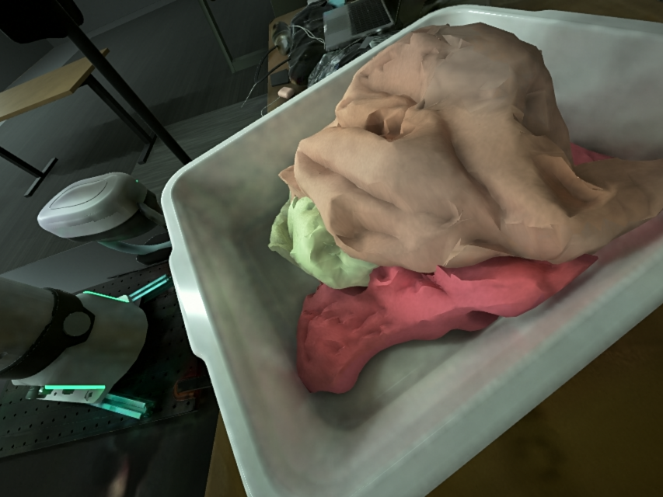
Input: Camera distance of the peach clothes @ x=459, y=116?
a. 5.1 in
b. 3.1 in
Output: a
Input: What's the straight distance from the light green clothes @ x=312, y=237 over to the peach clothes @ x=459, y=116?
a. 4.2 in
b. 8.2 in
c. 16.2 in
Output: a
Input: What's farther from the viewpoint: the point at x=275, y=346 or the point at x=61, y=495?
a. the point at x=275, y=346
b. the point at x=61, y=495
Output: b
Input: Does the light green clothes @ x=312, y=237 fall at a range of less than 10 in from the camera?
a. Yes
b. No
Output: a
Input: Range to the red clothes @ x=396, y=309?
a. 7.0 in
b. 13.0 in
Output: a
